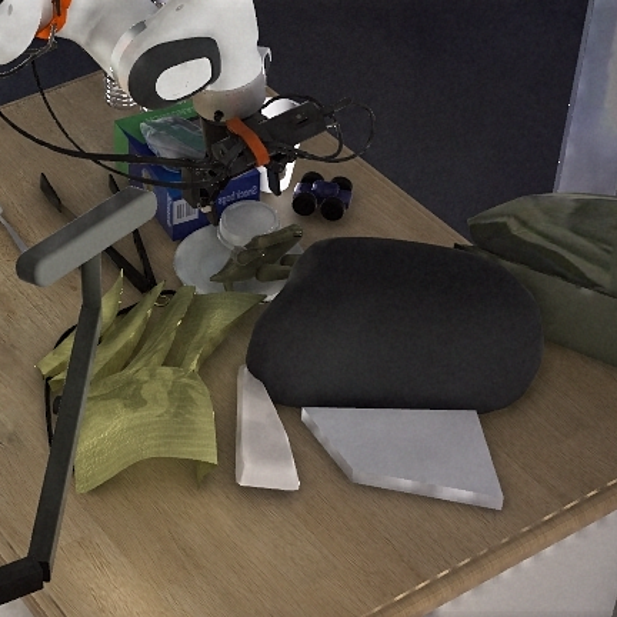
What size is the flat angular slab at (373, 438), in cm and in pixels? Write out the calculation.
Physical span ≈ 20.8 cm
Edges: (307, 426), (491, 460)
Span in the image = √((491 − 307)² + (460 − 426)²) = 187 px
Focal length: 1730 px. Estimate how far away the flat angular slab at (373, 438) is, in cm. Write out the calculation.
Distance = focal length × physical span / span in the image = 1730 × 20.8 / 187 = 192.4 cm
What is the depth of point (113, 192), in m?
2.340
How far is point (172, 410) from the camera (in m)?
1.941
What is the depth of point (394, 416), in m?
1.977
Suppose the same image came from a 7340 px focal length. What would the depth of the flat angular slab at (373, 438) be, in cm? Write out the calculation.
Distance = focal length × physical span / span in the image = 7340 × 20.8 / 187 = 816.4 cm
